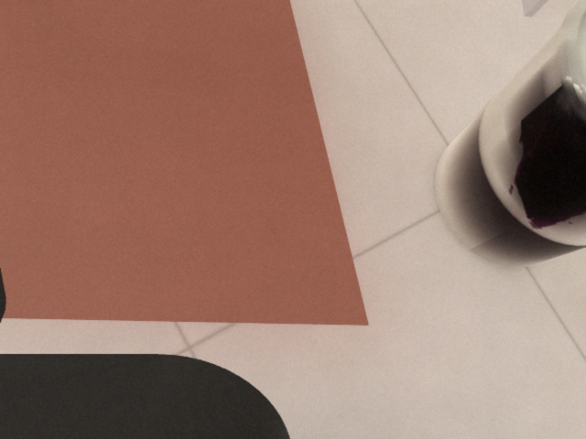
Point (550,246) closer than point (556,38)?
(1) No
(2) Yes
(1)
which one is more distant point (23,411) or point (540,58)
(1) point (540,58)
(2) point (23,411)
(1)
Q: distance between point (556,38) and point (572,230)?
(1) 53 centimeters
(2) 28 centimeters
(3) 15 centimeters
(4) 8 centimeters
(2)
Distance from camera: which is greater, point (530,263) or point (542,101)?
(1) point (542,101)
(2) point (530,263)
(2)
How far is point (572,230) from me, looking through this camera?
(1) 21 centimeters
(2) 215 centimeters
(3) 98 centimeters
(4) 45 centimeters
(3)
